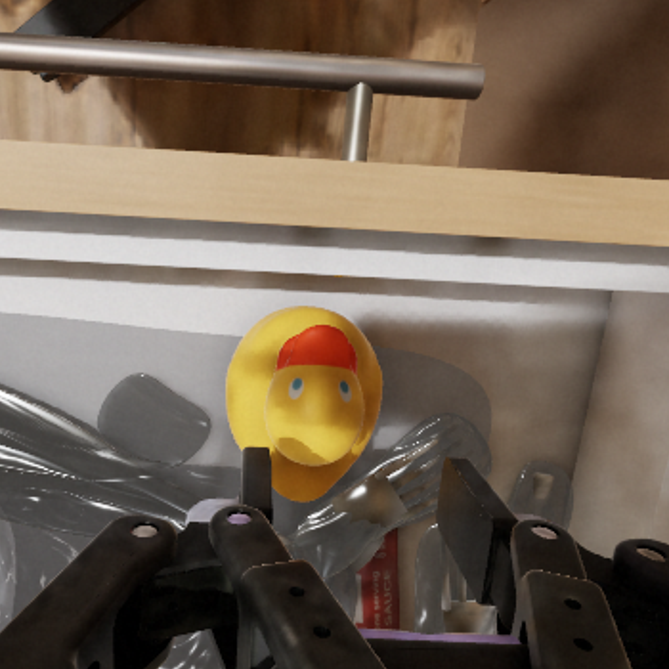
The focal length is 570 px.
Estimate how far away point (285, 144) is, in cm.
91.2
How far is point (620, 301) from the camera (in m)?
0.241
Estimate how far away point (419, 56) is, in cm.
88.4
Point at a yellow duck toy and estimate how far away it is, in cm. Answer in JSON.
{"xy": [287, 392], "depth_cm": 18.8}
